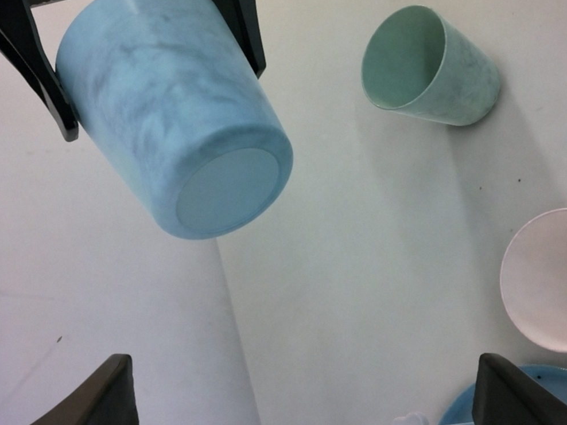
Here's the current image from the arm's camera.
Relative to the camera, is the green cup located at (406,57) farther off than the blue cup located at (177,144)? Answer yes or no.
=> yes
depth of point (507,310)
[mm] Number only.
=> 374
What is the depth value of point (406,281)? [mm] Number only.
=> 538
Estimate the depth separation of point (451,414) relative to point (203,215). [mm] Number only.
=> 230
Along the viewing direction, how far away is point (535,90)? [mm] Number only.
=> 478
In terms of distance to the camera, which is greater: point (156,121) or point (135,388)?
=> point (135,388)
